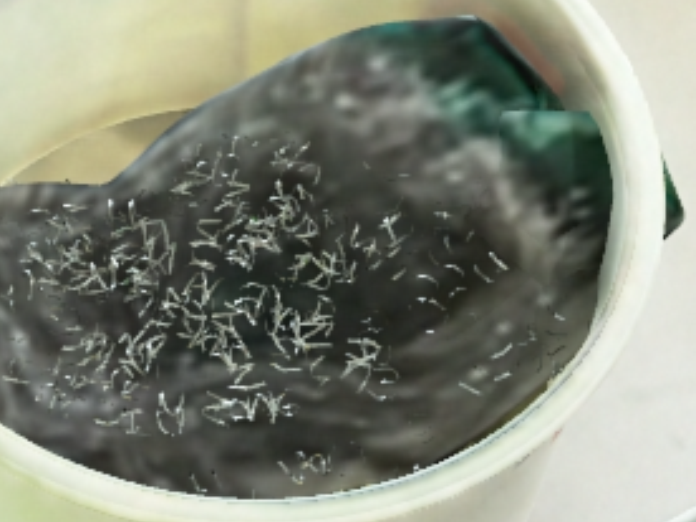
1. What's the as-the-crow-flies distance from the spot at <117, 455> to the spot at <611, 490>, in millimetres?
approx. 91 millimetres
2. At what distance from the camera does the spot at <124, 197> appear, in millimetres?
approx. 474 millimetres
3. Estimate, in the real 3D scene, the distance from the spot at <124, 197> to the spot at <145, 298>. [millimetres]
approx. 20 millimetres
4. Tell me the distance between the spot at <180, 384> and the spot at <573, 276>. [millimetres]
approx. 57 millimetres
